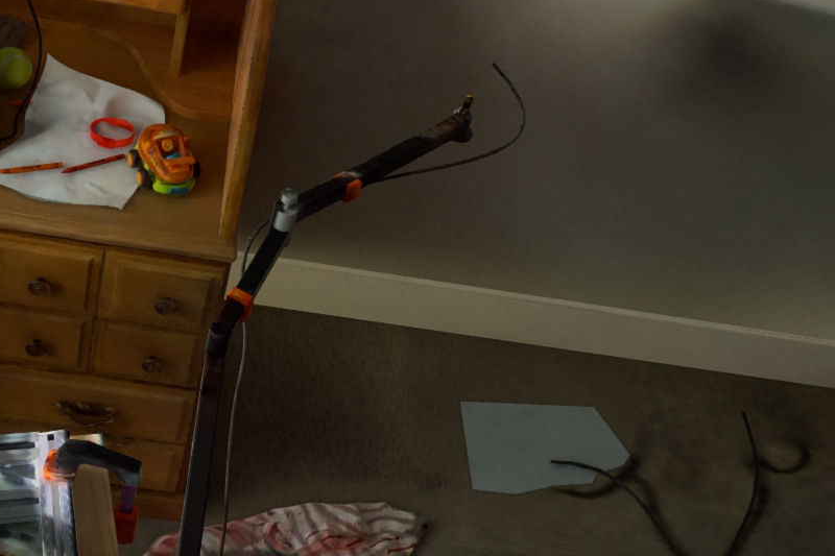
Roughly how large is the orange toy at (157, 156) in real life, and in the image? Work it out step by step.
True span ≈ 10.2 cm
Endpoints: (137, 143), (195, 181)
Apparent span = sqrt((195 - 137)^2 + (181 - 143)^2) = 69 px
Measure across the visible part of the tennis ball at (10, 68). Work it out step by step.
True span ≈ 6.4 cm
Endpoints: (10, 46), (10, 88)
Apparent span = 88 - 46 = 42 px
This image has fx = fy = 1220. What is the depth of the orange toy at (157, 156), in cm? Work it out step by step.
Distance from the camera = focal length * true span / apparent span = 1220 * 10.2 / 69 = 180.3 cm
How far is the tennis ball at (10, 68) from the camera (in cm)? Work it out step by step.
Distance from the camera = focal length * true span / apparent span = 1220 * 6.4 / 42 = 185.9 cm
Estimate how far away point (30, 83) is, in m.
1.953
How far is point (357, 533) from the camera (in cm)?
226.1
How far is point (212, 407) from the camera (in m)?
1.148
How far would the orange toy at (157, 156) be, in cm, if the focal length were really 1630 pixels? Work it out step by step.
Distance from the camera = focal length * true span / apparent span = 1630 * 10.2 / 69 = 241.0 cm
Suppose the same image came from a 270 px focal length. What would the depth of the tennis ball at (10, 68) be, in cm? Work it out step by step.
Distance from the camera = focal length * true span / apparent span = 270 * 6.4 / 42 = 41.1 cm
